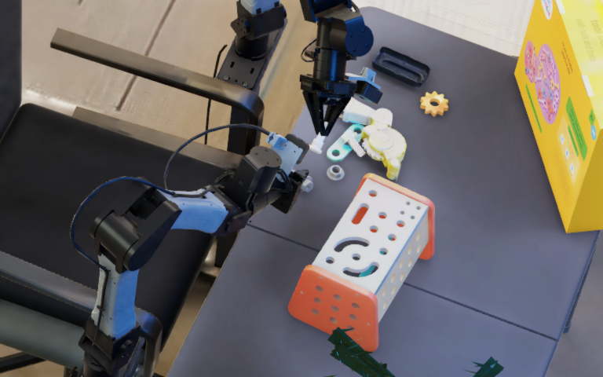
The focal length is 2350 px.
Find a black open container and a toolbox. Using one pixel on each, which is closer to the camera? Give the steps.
Black open container: at (392, 59), depth: about 454.3 cm
Toolbox: at (392, 228), depth: about 411.1 cm
Comparison: 411.1 < 454.3
Closer: toolbox
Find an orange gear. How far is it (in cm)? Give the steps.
Pixel: (429, 98)
Edges: (420, 103), (447, 103)
Span in the image = 447 - 420 = 27 px
Real span: about 5.1 cm
Distance from the camera = focal length * real span / span in the image = 2350 * 5.1 / 27 = 443.9 cm
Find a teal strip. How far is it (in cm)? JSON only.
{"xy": [342, 148], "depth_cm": 439.7}
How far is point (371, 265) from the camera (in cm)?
406.9
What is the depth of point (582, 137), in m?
4.20
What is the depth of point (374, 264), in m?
4.07
